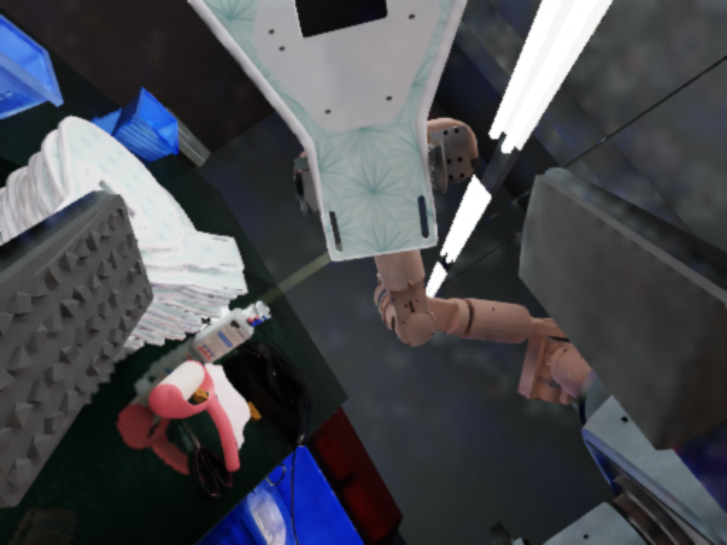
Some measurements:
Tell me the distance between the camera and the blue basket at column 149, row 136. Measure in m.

1.189

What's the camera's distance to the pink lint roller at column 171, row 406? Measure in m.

0.573

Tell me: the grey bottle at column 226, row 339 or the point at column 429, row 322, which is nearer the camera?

point at column 429, row 322

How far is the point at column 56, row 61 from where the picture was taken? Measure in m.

1.115

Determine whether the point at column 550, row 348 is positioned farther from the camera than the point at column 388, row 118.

Yes.

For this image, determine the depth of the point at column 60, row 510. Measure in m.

0.379

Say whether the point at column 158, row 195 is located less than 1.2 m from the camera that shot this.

Yes.

